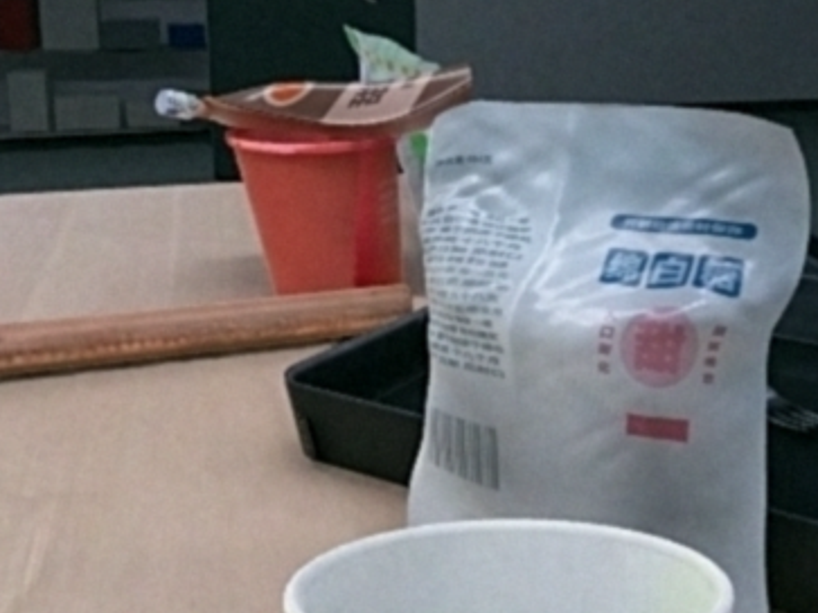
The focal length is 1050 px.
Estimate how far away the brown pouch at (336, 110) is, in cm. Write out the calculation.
True span ≈ 16.8 cm
Edge pixels: (221, 123), (470, 95)
Span in the image = √((470 − 221)² + (123 − 95)²) = 251 px
Depth = focal length × true span / span in the image = 1050 × 16.8 / 251 = 70.3 cm
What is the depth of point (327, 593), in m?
0.192
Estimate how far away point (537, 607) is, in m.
0.214
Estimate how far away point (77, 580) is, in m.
0.373
